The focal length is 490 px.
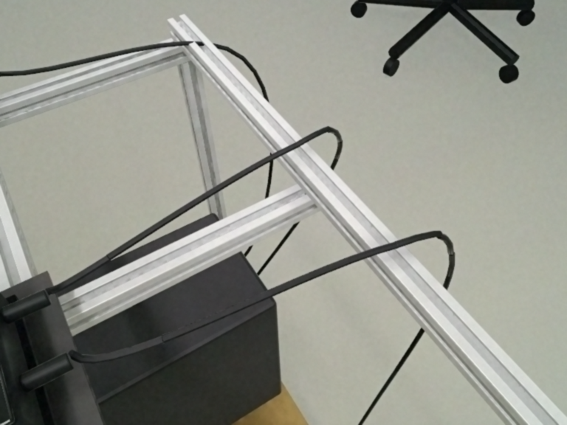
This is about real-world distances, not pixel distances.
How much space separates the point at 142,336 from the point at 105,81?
0.268m

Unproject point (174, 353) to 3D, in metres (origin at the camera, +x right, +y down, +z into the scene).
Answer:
(-0.115, 0.149, 0.515)

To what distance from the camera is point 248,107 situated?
40.2 centimetres

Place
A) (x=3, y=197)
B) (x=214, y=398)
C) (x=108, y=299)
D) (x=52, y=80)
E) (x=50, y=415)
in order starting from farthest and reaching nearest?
1. (x=214, y=398)
2. (x=52, y=80)
3. (x=3, y=197)
4. (x=108, y=299)
5. (x=50, y=415)

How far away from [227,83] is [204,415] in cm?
46.1

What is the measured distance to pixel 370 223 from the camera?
1.071 feet

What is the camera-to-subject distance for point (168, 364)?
51.0 cm

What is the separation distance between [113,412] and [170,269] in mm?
272

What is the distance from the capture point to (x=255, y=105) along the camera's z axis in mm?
413

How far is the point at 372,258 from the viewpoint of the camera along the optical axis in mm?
325

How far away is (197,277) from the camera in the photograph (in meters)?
0.573

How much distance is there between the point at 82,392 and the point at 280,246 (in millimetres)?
349

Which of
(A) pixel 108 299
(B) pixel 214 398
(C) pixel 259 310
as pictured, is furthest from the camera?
(B) pixel 214 398

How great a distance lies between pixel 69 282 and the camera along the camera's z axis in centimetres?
26.8

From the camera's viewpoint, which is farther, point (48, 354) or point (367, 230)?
point (367, 230)

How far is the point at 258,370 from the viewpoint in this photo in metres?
0.657

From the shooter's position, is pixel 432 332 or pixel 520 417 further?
pixel 432 332

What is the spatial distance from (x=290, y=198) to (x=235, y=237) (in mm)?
56

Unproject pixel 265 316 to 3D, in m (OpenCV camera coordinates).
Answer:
(-0.021, 0.119, 0.555)

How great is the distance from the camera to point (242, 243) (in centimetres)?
35.7

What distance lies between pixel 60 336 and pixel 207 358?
0.964 ft

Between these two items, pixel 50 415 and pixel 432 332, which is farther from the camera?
pixel 432 332

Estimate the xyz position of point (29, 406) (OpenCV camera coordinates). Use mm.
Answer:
(-113, 86, 218)
